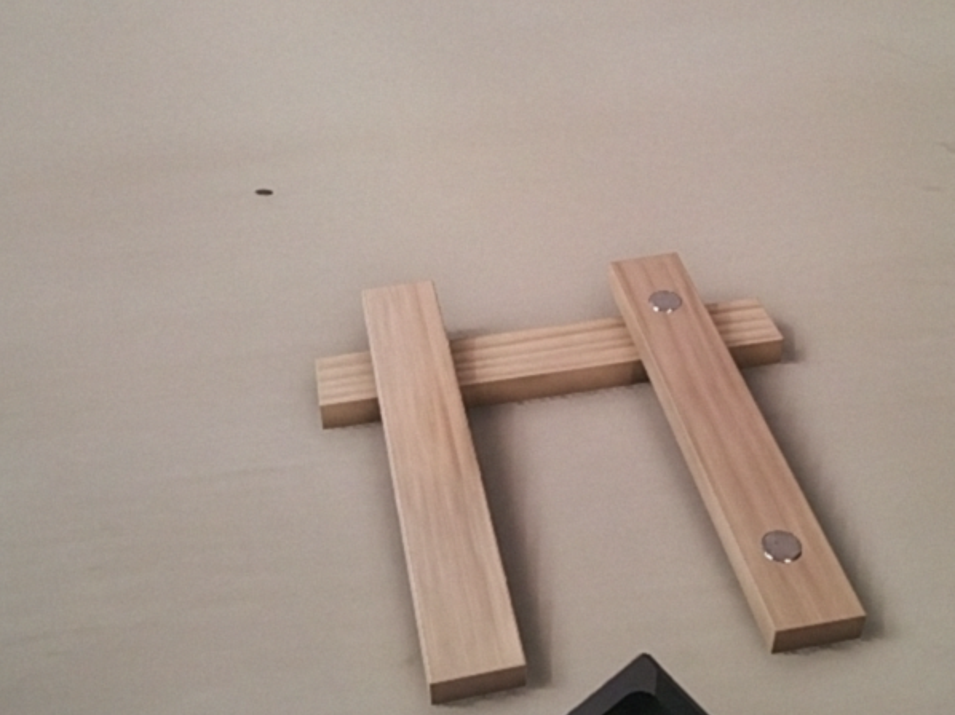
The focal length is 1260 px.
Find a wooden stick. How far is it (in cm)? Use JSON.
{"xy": [732, 430], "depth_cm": 26.2}
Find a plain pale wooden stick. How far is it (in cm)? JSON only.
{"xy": [424, 418], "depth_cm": 26.7}
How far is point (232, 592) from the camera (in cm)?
24.6
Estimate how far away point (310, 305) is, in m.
0.327
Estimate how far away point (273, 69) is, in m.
0.454
